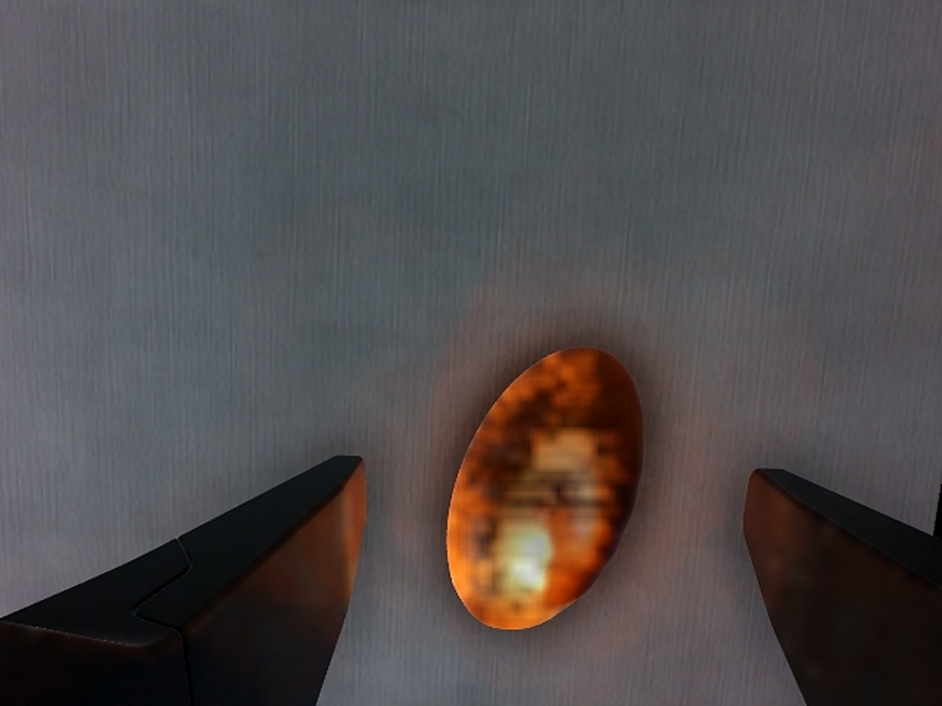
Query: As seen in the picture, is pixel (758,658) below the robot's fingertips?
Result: yes
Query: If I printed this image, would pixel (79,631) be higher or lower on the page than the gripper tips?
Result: lower
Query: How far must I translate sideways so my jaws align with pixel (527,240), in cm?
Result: left: 0.4
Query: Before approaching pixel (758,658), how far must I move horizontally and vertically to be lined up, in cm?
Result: right: 3.9; down: 3.9
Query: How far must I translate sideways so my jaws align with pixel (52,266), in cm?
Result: left: 8.4
